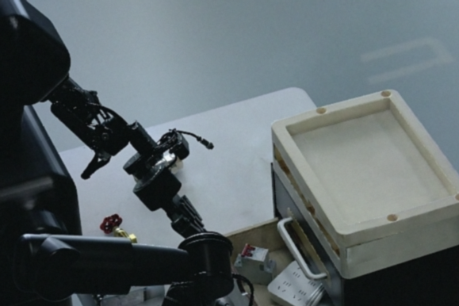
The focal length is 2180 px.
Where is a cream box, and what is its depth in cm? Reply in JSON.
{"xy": [395, 203], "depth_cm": 382.1}
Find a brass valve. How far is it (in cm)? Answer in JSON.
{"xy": [113, 226], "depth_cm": 418.1}
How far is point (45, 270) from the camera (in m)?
3.294
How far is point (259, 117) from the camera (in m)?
4.473
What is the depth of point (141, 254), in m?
3.373
